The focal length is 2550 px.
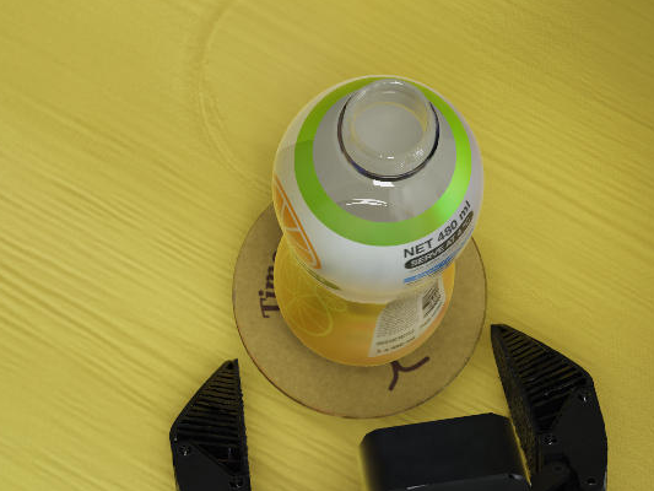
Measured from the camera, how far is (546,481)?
871 mm

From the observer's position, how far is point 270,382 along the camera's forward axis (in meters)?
0.94

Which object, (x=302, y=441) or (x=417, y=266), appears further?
(x=302, y=441)

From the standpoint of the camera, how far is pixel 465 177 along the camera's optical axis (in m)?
0.79

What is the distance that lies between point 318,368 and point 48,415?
0.331 feet

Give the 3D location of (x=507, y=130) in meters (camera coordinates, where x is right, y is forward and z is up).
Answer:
(0.069, 0.971, 0.044)

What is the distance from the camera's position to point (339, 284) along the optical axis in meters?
0.81

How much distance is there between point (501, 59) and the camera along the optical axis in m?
0.98

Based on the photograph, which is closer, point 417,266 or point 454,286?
point 417,266

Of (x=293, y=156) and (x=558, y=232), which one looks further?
(x=558, y=232)

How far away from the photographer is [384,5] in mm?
983

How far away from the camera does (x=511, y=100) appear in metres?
0.97

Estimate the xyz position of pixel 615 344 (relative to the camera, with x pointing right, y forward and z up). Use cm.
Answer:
(10.8, 95.1, -3.7)

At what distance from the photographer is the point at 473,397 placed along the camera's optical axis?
94.4 centimetres

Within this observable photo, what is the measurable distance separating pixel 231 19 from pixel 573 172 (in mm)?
144

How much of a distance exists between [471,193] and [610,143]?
0.635 ft

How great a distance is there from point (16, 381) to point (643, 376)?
0.23 metres

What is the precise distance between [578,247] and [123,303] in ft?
0.57

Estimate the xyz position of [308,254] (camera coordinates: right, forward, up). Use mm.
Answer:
(-6, 799, -3)

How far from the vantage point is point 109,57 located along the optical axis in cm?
97.4
